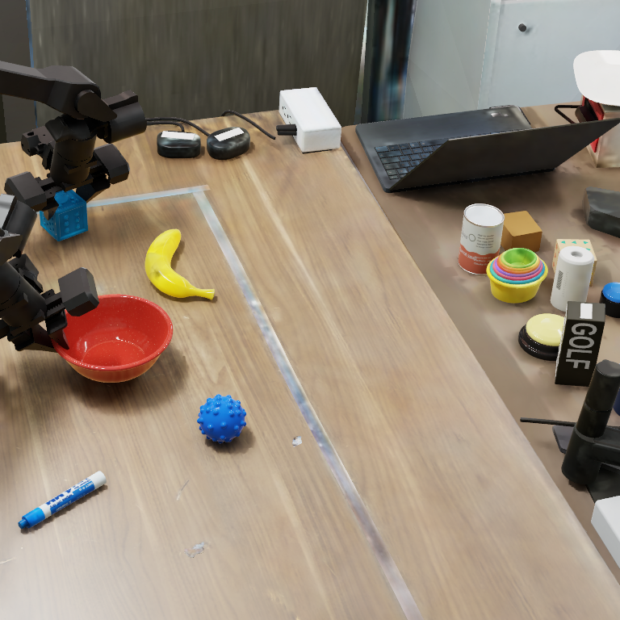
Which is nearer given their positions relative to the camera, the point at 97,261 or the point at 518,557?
the point at 518,557

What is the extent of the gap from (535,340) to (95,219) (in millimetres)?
714

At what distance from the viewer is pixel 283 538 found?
1.780 m

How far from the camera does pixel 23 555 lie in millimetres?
1742

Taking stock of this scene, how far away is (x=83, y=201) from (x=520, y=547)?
88.5 cm

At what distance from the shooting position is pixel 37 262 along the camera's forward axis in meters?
2.207

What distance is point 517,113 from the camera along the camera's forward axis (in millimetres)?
2699

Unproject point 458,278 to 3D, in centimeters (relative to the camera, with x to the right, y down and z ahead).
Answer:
(23.5, -5.0, 230.5)

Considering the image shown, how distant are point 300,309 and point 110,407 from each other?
0.340 m

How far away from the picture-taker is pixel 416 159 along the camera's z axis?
2.557 meters

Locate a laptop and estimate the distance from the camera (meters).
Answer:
(508, 128), 2.654 meters

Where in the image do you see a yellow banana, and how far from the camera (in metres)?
[169, 240], 2.206 metres

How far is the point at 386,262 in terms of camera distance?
2242mm

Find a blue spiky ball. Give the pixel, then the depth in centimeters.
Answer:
[224,416], 187.5 centimeters

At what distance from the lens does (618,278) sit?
2.320 metres

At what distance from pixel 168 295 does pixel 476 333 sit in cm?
46.6

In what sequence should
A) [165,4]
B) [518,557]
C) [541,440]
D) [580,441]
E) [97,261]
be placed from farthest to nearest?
[165,4] > [97,261] > [541,440] > [580,441] > [518,557]

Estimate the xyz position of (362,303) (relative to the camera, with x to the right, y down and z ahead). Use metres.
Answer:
(0.077, -0.010, 2.159)

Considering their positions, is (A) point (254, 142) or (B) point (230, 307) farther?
(A) point (254, 142)

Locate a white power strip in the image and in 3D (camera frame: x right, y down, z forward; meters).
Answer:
(305, 105), at (-0.008, -0.353, 2.519)

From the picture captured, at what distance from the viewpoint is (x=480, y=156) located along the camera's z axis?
7.894ft
